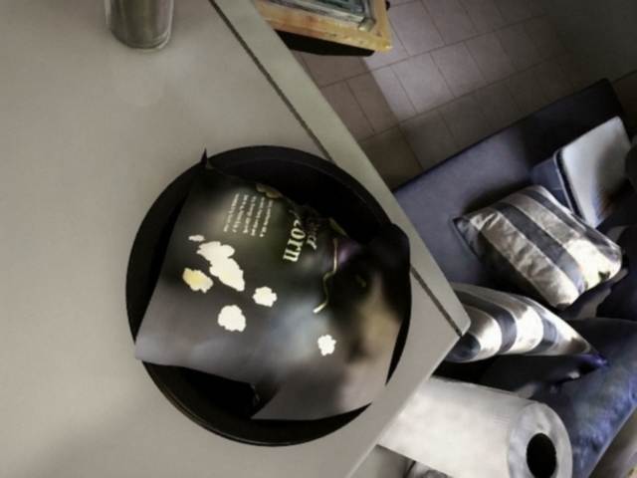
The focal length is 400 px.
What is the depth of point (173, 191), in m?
0.223
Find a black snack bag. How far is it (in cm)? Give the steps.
Location: (305, 350)
Edges: (164, 258), (394, 349)
Size in pixels = √((394 - 164)² + (349 - 258)²) = 247 px
Real size ≈ 13.9 cm
Depth = focal length × real size / size in pixels = 400 × 13.9 / 247 = 22.5 cm
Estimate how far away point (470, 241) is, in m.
1.384
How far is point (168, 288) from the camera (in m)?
0.197
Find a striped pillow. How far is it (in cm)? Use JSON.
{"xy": [572, 266], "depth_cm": 128.5}
